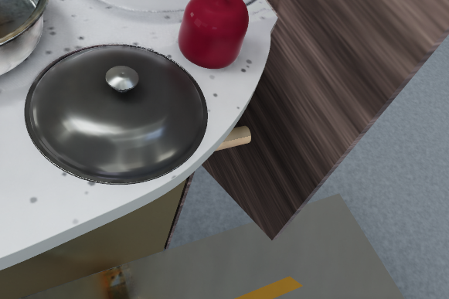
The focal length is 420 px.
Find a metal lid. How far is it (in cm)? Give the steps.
Pixel: (150, 101)
Edges: (23, 113), (207, 113)
Apparent size = 207 - 23 = 184 px
Actual size ~ 9.3 cm
Distance from the camera = focal length * actual size / apparent size = 420 * 9.3 / 184 = 21.2 cm
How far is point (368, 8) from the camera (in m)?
0.226
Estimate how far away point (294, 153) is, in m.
0.317
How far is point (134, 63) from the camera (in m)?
0.226
